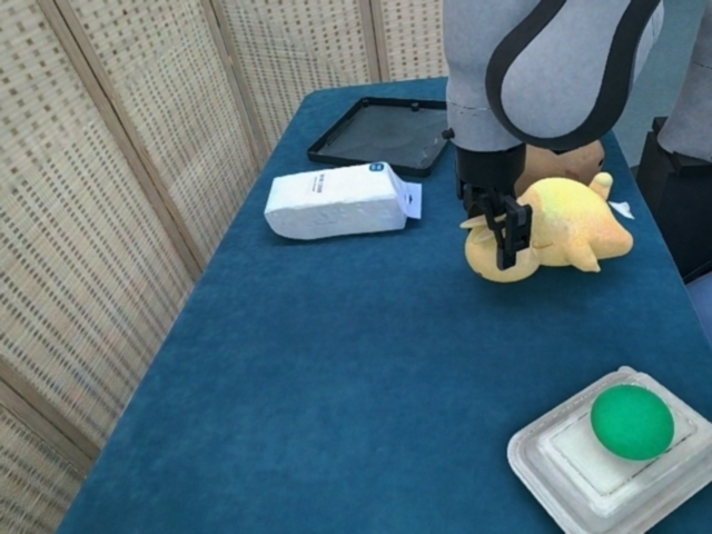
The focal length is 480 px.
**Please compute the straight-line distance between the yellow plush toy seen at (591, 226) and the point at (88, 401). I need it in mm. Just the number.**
965

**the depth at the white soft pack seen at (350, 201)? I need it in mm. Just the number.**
762

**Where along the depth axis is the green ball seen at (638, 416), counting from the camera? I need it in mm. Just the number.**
382

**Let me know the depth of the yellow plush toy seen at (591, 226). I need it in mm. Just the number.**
578

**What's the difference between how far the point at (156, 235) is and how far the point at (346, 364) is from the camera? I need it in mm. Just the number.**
523

